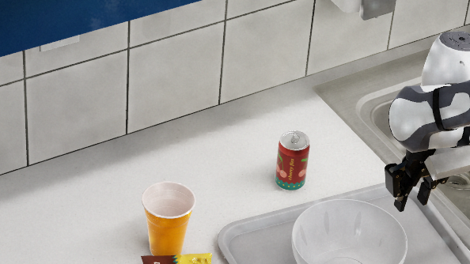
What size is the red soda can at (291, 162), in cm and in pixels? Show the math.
True size ≈ 11.3 cm
Edge pixels: (288, 191), (296, 130)
Apparent size = √((296 - 288)² + (191 - 130)²) = 62 px
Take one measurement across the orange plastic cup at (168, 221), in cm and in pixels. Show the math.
True size ≈ 12.8 cm
Edge pixels: (168, 181), (168, 255)
Apparent size = 255 - 181 = 74 px
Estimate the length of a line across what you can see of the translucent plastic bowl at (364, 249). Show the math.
True size ≈ 20.4 cm
Edge pixels: (292, 248), (407, 248)
Apparent size = 407 - 292 = 115 px
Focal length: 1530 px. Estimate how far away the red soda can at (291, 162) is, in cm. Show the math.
Distance = focal length × true size / apparent size = 1530 × 11.3 / 62 = 278.9 cm
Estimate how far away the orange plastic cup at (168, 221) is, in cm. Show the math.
Distance = focal length × true size / apparent size = 1530 × 12.8 / 74 = 264.6 cm
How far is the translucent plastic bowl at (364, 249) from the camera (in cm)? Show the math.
Distance = focal length × true size / apparent size = 1530 × 20.4 / 115 = 271.4 cm
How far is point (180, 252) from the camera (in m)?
2.654
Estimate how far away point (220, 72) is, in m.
2.913
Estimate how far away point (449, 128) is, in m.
2.205
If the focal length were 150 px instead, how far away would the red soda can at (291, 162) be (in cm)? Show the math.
Distance = focal length × true size / apparent size = 150 × 11.3 / 62 = 27.3 cm
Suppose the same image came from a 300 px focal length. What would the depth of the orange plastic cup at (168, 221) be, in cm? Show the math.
Distance = focal length × true size / apparent size = 300 × 12.8 / 74 = 51.9 cm
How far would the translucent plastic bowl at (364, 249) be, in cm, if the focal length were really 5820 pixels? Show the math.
Distance = focal length × true size / apparent size = 5820 × 20.4 / 115 = 1032.4 cm
